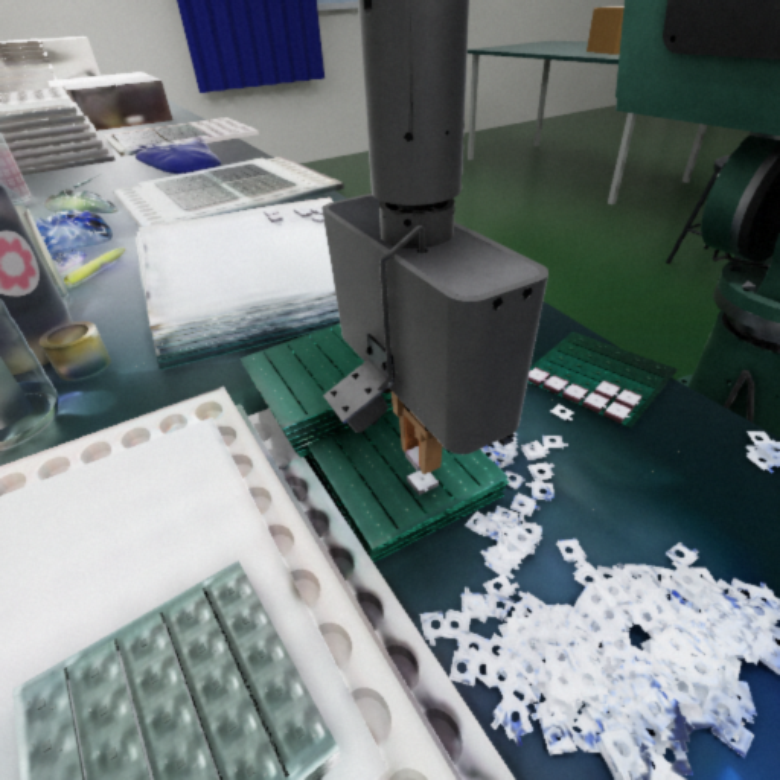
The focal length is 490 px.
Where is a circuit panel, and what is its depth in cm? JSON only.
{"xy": [192, 629], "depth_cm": 25.7}
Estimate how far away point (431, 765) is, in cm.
21.5
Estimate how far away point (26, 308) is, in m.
0.515
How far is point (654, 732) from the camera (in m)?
0.256
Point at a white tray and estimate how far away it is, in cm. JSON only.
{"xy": [140, 195], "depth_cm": 101.5}
